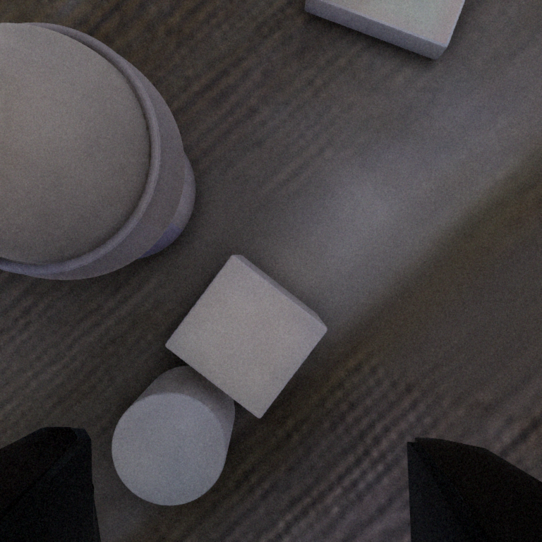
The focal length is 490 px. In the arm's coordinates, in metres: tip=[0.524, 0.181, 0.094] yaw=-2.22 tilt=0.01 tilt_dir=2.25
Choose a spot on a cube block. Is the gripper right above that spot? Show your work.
Cube block: at (241, 308)
Going straight down, the gripper lands at: (261, 390)
Gap right in the image ≈ -0.004 m
Gap up in the image ≈ 0.030 m
Image right, in the arm's axes = (cos(yaw), sin(yaw)) = (cos(-2.22), sin(-2.22)) = (-0.605, -0.797)
Image up, in the arm's axes = (-sin(yaw), cos(yaw)) = (0.797, -0.605)
Move = gap right × image right + gap up × image up = -0.004 × (-0.605, -0.797) + 0.030 × (0.797, -0.605) = (0.026, -0.015) m
Target = tip + move = (0.524, 0.181) + (0.026, -0.015) = (0.550, 0.166) m
Distance to move = √(0.026² + (-0.015)²) = 0.030 m
Lined up (within 0.02 m)? 0.030 ≥ 0.02, so no
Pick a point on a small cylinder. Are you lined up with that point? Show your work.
Small cylinder: at (186, 452)
Going straight down, the gripper lands at: (261, 390)
Gap right in the image ≈ -0.017 m
Gap up in the image ≈ -0.007 m
Image right, in the arm's axes = (cos(yaw), sin(yaw)) = (cos(-2.22), sin(-2.22)) = (-0.605, -0.797)
Image up, in the arm's axes = (-sin(yaw), cos(yaw)) = (0.797, -0.605)
Move = gap right × image right + gap up × image up = -0.017 × (-0.605, -0.797) + (-0.007) × (0.797, -0.605) = (0.005, 0.018) m
Target = tip + move = (0.524, 0.181) + (0.005, 0.018) = (0.529, 0.199) m
Distance to move = √(0.005² + 0.018²) = 0.019 m
Lined up (within 0.02 m)? 0.019 < 0.02, so yes
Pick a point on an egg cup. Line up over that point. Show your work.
Egg cup: at (161, 227)
Going straight down, the gripper lands at: (261, 390)
Gap right in the image ≈ -0.020 m
Gap up in the image ≈ 0.048 m
Image right, in the arm's axes = (cos(yaw), sin(yaw)) = (cos(-2.22), sin(-2.22)) = (-0.605, -0.797)
Image up, in the arm's axes = (-sin(yaw), cos(yaw)) = (0.797, -0.605)
Move = gap right × image right + gap up × image up = -0.020 × (-0.605, -0.797) + 0.048 × (0.797, -0.605) = (0.050, -0.013) m
Target = tip + move = (0.524, 0.181) + (0.050, -0.013) = (0.574, 0.168) m
Distance to move = √(0.050² + (-0.013)²) = 0.052 m
Lined up before the move (within 0.02 m)? 0.052 ≥ 0.02, so no
